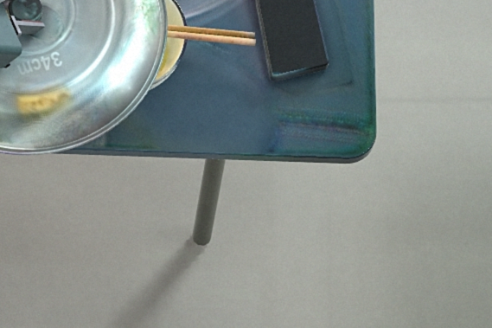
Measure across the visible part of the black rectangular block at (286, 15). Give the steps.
Actual size: about 7.3 cm
Edge pixels: (259, 22), (316, 8)
Size in pixels = sqrt((316 - 259)^2 + (22 - 8)^2) = 59 px
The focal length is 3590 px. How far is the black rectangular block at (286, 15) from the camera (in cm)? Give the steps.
Distance from the camera = focal length * actual size / size in pixels = 3590 * 7.3 / 59 = 444.2 cm
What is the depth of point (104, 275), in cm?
515.8
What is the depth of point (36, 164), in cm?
522.2
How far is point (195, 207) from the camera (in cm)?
520.2
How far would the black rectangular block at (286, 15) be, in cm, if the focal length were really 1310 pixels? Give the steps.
Distance from the camera = focal length * actual size / size in pixels = 1310 * 7.3 / 59 = 162.1 cm
